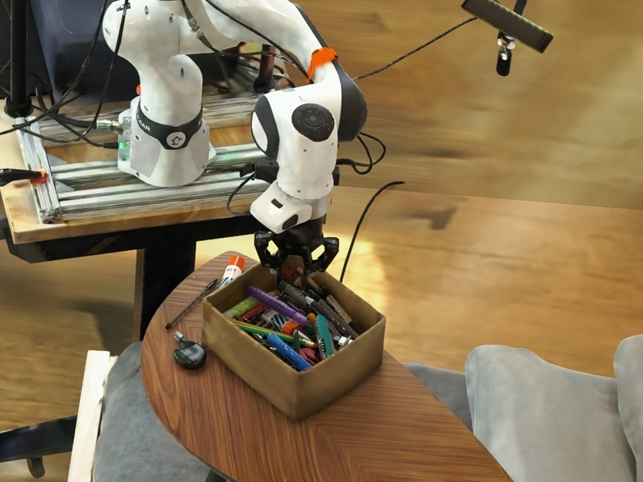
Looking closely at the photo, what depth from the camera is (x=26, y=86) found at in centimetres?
509.8

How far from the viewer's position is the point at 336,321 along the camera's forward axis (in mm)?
4397

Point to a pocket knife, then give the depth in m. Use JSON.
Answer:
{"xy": [322, 340], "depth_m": 4.358}

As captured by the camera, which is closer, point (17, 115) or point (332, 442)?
point (332, 442)

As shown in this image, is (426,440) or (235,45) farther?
(235,45)

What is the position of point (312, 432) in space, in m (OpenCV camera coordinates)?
(-0.014, 0.307, 4.314)

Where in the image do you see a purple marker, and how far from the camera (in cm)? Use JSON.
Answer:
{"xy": [258, 292], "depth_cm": 442.8}

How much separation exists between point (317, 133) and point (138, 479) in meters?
1.014

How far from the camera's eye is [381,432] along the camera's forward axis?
432.4 cm

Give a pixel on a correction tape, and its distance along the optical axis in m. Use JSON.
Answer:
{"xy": [192, 362], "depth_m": 4.380}

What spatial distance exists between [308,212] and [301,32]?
0.304 m

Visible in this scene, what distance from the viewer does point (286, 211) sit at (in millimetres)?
4177

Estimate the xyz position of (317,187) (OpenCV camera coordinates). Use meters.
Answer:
(-0.006, -0.083, 4.169)

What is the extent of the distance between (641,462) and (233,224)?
92.4 centimetres

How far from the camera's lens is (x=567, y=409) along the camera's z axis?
15.643ft

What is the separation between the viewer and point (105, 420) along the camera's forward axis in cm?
502.1

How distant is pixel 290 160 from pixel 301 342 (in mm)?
370

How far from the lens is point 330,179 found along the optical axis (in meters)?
4.191

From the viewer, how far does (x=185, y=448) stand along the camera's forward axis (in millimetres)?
4281

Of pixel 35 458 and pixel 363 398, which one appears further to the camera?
pixel 35 458
